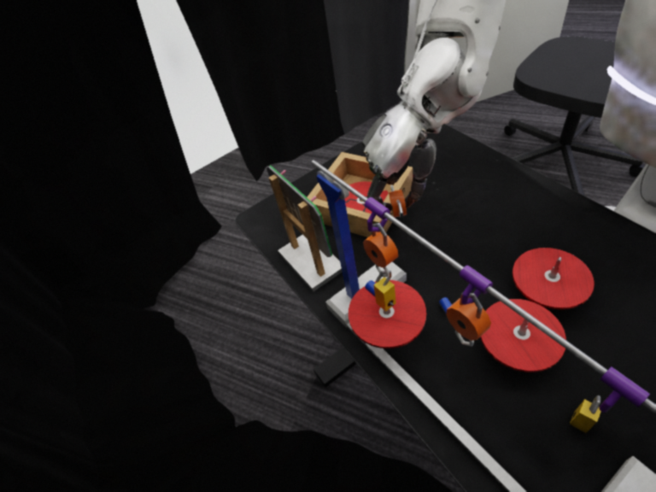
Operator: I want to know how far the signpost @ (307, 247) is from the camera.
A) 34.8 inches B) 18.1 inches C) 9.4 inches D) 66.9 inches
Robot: A)
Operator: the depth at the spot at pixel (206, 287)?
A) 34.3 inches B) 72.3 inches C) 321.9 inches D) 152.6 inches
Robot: B)
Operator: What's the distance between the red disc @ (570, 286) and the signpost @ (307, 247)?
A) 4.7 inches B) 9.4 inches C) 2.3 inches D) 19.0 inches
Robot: D)
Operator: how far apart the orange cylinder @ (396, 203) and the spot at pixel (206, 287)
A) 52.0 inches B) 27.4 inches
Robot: A)
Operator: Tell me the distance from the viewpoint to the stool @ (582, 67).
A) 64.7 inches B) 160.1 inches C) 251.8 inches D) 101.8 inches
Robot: A)
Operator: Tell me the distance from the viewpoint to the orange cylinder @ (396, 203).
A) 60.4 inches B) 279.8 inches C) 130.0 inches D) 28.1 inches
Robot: D)
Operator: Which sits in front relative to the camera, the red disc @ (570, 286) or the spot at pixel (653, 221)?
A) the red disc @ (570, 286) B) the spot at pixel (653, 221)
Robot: A)
